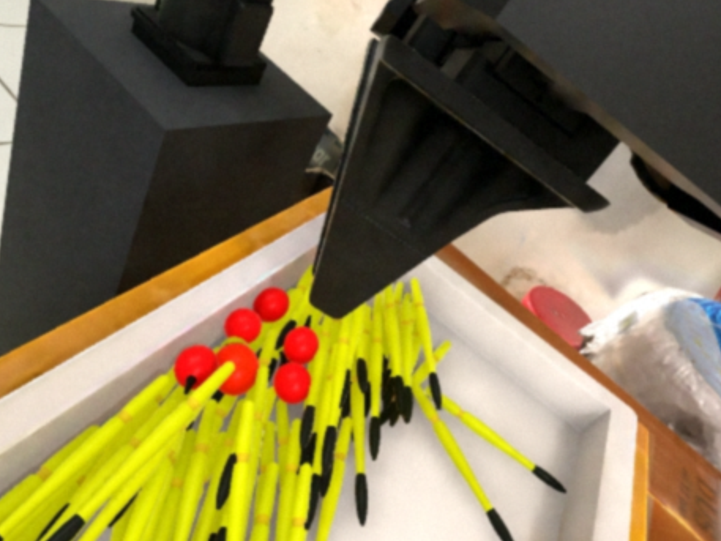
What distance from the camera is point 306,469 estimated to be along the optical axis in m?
0.15

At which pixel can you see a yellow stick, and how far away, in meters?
[496,440], 0.197 meters

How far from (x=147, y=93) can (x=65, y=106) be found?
0.07 meters

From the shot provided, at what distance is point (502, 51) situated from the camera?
0.11 m

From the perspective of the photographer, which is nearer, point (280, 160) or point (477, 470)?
point (477, 470)

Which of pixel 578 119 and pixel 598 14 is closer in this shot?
pixel 598 14

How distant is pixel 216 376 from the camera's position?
5.54 inches

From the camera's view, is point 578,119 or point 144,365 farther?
point 144,365

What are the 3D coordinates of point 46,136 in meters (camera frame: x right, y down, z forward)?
(-0.205, -0.088, 0.359)

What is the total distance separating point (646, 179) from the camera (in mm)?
179

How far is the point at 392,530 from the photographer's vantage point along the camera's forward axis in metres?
0.16

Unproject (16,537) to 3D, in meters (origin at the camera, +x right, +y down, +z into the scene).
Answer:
(-0.069, 0.053, 0.115)

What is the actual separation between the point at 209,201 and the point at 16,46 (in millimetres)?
756

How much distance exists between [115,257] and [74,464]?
24.9 cm

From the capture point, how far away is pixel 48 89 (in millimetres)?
342

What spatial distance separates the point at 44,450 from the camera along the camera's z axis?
0.13 meters

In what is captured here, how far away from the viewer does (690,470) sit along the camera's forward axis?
27.8 cm

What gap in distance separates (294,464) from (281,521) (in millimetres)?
14
